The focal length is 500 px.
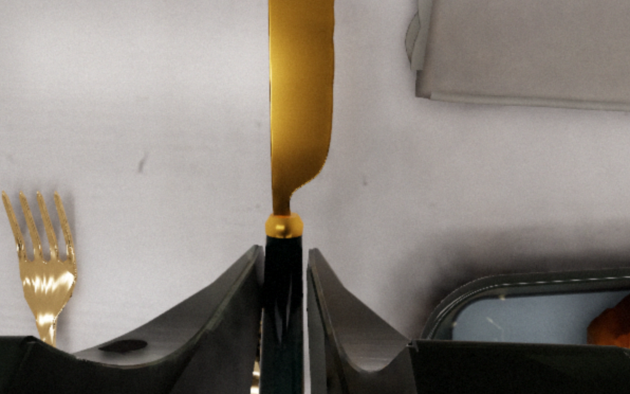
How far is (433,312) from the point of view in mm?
198

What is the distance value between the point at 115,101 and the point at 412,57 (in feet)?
0.391

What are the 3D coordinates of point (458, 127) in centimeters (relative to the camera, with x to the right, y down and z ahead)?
(5.8, -2.8, 20.3)

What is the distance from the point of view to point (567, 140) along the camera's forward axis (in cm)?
20.5

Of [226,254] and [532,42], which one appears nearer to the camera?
[532,42]

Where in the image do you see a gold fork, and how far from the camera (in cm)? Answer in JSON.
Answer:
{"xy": [58, 281], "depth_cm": 21.4}

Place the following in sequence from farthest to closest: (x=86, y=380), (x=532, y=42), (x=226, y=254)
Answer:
(x=226, y=254), (x=532, y=42), (x=86, y=380)

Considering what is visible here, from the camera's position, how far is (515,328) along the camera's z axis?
0.223 m

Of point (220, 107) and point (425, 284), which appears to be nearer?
point (220, 107)

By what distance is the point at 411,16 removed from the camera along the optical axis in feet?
0.630

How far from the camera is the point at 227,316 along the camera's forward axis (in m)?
0.102

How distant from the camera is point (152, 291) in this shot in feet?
0.722

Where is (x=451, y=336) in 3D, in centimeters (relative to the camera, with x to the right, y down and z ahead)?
(6.1, 6.2, 22.4)

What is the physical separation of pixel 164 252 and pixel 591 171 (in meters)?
0.184

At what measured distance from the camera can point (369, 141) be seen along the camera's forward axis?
0.204m

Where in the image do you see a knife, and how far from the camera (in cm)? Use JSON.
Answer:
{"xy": [306, 117], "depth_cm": 13.6}

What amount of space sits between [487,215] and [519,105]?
0.155 feet

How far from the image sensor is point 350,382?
67mm

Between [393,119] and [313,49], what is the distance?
0.078 metres
